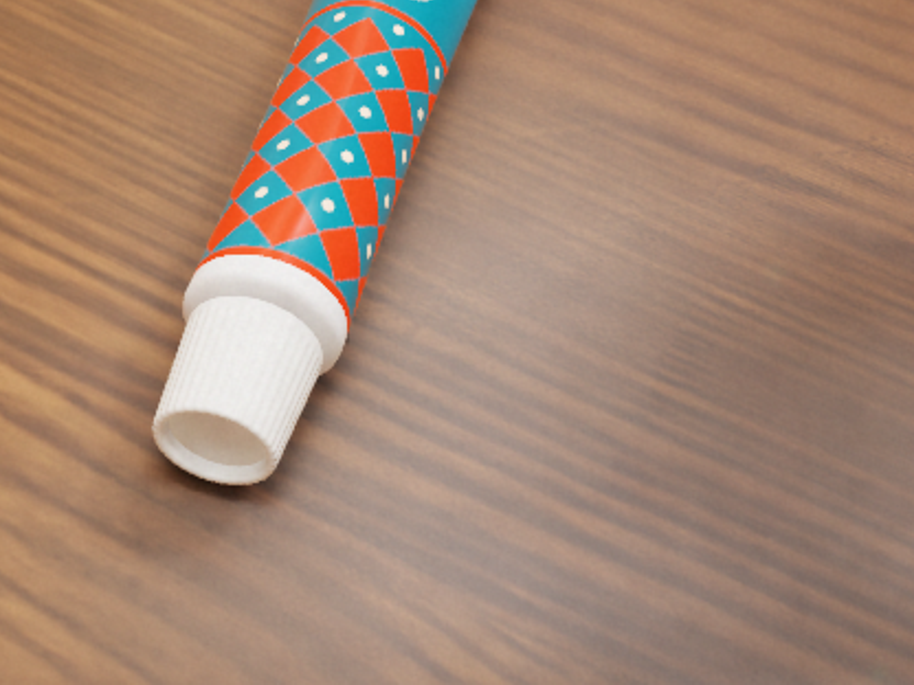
### What is the true length of the toothpaste cap, not its size in pixels (inches)?
0.9

### How wide does the toothpaste cap measure (inches)?
0.7

